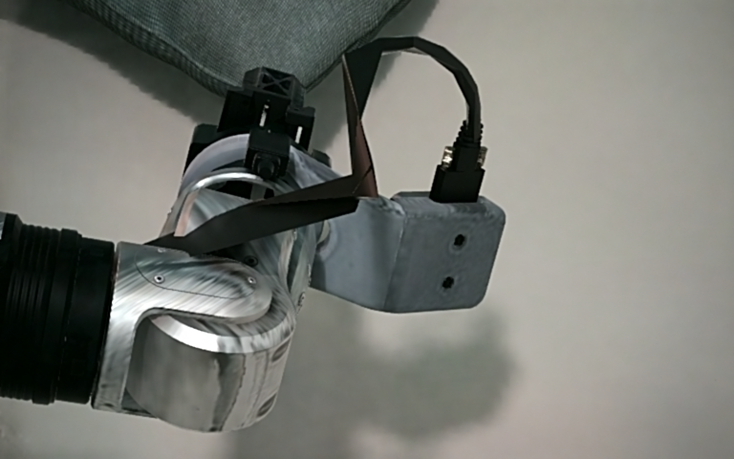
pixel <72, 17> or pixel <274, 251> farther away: Pixel <72, 17>.
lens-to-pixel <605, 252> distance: 0.94 meters.
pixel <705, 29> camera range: 1.05 meters.
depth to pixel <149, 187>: 0.94 meters.
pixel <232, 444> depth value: 0.86 meters.
